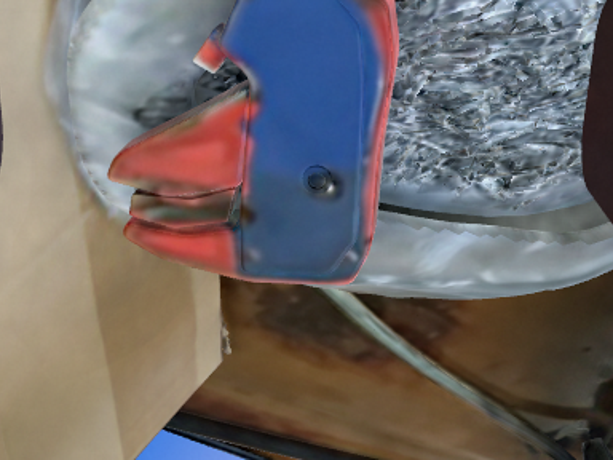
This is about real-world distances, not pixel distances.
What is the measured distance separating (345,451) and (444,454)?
0.187 feet

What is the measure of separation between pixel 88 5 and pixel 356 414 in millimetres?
316

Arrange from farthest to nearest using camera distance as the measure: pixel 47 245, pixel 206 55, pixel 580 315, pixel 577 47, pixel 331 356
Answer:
pixel 331 356 > pixel 580 315 > pixel 47 245 > pixel 577 47 > pixel 206 55

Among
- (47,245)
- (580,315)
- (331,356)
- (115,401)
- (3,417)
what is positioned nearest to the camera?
(47,245)

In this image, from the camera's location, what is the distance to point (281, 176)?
0.794 feet

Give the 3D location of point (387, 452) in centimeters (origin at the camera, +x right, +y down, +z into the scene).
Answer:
(4.7, 12.9, 52.8)

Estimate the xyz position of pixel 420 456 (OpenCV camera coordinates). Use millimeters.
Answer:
(66, 130, 526)

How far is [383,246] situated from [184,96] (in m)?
0.083

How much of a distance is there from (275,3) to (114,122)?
0.073 m

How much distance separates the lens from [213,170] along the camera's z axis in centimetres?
24.8

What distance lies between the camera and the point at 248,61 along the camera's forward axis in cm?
22.9

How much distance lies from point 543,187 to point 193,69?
0.126m

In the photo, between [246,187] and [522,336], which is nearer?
[246,187]

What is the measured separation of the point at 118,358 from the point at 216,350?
93mm

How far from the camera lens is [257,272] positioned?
0.843ft

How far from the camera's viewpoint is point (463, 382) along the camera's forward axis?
0.472 metres

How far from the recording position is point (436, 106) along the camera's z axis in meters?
0.280

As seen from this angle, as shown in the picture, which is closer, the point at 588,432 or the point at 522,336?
the point at 522,336

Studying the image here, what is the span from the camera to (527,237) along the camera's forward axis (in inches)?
11.65

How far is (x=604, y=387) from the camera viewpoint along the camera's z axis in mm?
460

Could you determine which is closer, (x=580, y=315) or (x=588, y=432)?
(x=580, y=315)

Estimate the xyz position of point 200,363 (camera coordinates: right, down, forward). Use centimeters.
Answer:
(-5.2, 6.5, 44.4)

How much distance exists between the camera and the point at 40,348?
31.4 cm
